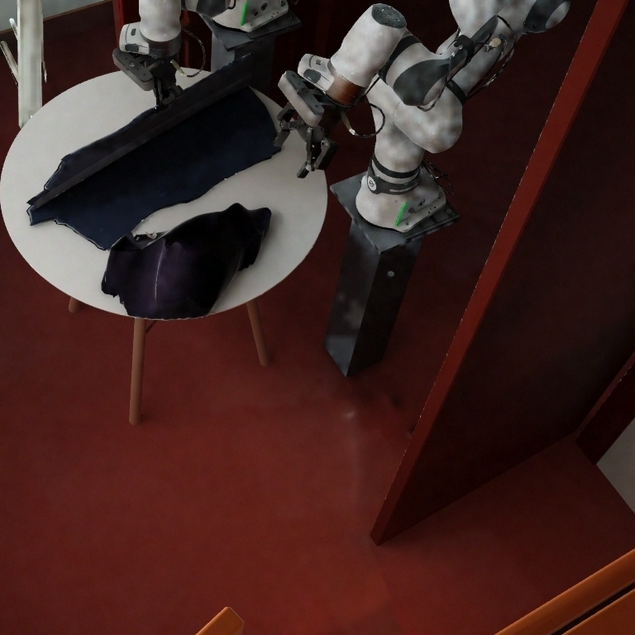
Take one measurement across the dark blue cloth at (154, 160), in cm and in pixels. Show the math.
True span ≈ 24.0 cm
Opposite edges: (131, 120), (179, 204)
Span in the image = √((179 - 131)² + (204 - 120)²) = 97 px
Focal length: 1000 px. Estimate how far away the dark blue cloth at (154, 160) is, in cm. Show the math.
Depth = focal length × true span / span in the image = 1000 × 24.0 / 97 = 247.4 cm
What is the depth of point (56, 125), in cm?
255.0
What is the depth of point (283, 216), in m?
2.442
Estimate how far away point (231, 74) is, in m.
2.478
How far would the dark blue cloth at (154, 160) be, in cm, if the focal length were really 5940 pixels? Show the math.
Depth = focal length × true span / span in the image = 5940 × 24.0 / 97 = 1469.7 cm
